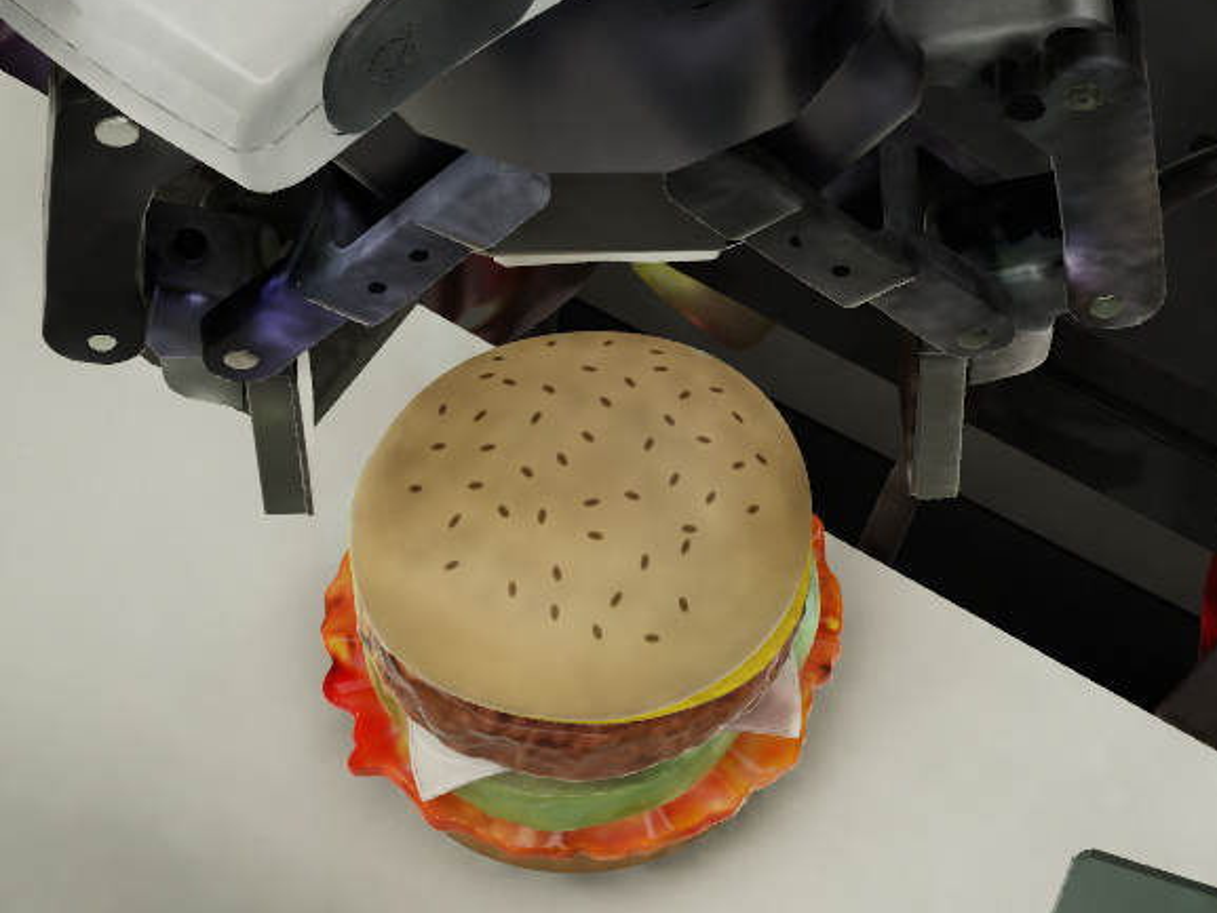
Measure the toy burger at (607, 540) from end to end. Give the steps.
Real span ≈ 8.1 cm
Endpoints: (511, 864), (667, 339)
Span in the image = √((667 - 511)² + (864 - 339)²) = 548 px
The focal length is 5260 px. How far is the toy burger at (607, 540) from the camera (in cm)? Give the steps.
Distance from the camera = focal length × real span / span in the image = 5260 × 8.1 / 548 = 77.7 cm
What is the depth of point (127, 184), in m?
0.681
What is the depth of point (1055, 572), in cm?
169.4
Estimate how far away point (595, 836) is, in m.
0.785
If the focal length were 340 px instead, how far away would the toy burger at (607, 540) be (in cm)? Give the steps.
Distance from the camera = focal length × real span / span in the image = 340 × 8.1 / 548 = 5.0 cm
